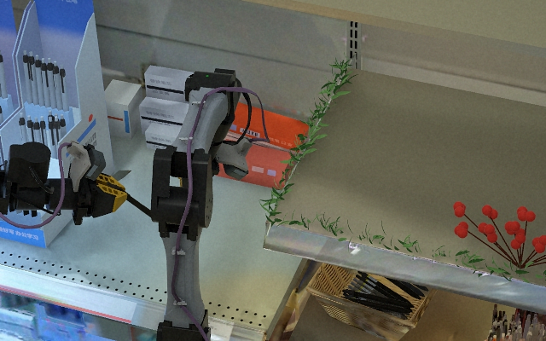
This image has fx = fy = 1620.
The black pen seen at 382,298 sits 313 cm from the camera.
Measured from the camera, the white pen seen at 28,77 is 308 cm away.
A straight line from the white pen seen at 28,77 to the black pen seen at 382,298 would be 80 cm long.
